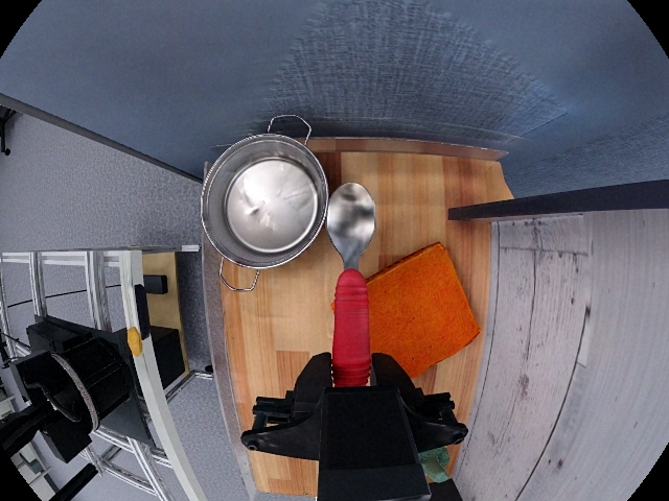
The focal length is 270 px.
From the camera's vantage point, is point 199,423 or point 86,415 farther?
point 199,423

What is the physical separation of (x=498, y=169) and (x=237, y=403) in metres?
0.351

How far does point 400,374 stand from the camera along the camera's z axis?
0.414ft

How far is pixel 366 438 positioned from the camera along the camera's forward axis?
0.064 m

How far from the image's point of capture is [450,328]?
214 millimetres

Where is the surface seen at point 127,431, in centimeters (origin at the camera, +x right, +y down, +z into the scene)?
(-29.0, 25.4, 22.8)

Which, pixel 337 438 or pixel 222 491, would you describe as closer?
pixel 337 438

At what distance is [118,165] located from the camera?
2.674ft

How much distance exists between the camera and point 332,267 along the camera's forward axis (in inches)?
8.76

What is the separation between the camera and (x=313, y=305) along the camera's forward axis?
22.4 centimetres

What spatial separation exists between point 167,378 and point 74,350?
1.950ft

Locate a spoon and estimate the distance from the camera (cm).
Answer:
(342, 211), 16.6 cm

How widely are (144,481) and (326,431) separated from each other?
1.857 ft

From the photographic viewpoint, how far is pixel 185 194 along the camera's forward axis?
32.22 inches

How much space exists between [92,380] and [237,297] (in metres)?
0.190

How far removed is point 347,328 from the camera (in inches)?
5.74

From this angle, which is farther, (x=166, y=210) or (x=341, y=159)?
(x=166, y=210)

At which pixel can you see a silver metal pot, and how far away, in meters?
(266, 219), 0.220 meters

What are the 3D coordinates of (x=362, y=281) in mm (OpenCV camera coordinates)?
(16, 18, 154)
